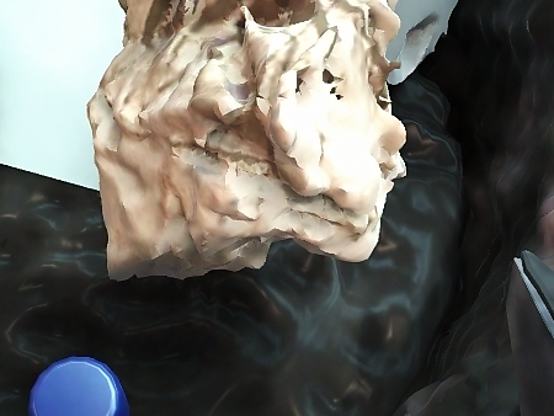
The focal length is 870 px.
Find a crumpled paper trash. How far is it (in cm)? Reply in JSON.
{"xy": [196, 187], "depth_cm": 14.1}
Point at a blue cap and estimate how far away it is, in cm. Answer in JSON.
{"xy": [75, 392], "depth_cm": 16.6}
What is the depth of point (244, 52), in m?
0.143
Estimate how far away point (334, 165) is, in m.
0.135
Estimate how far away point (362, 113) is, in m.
0.143
